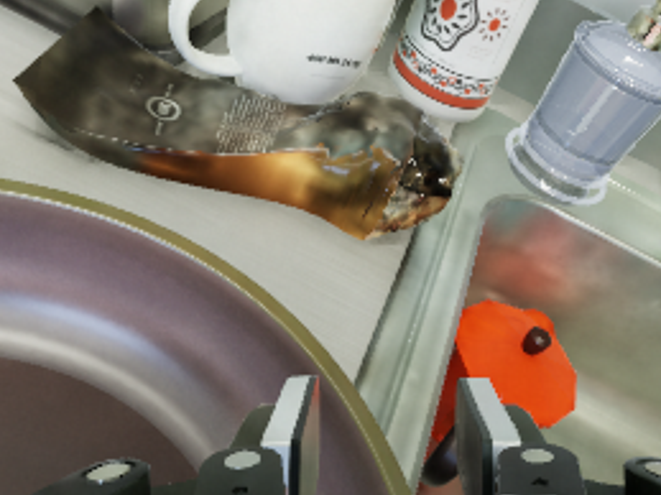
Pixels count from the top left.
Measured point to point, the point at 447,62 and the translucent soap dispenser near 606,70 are 12 cm apart.
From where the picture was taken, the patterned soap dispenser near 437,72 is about 49 cm away.
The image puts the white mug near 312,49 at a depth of 39 cm.
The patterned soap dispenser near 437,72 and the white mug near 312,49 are 14 cm apart.
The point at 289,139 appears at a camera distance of 38 cm.
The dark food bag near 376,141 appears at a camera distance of 37 cm.
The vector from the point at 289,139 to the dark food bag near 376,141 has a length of 5 cm.
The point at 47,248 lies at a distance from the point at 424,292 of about 20 cm.
